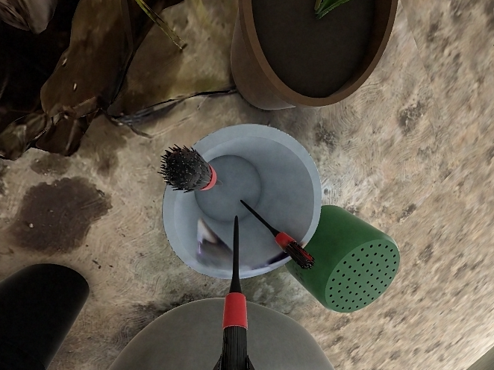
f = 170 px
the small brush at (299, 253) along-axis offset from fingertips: 11 centimeters
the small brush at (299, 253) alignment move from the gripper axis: 9 centimeters to the right; 6 centimeters up
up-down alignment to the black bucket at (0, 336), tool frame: 4 centimeters down
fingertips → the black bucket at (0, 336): 30 centimeters
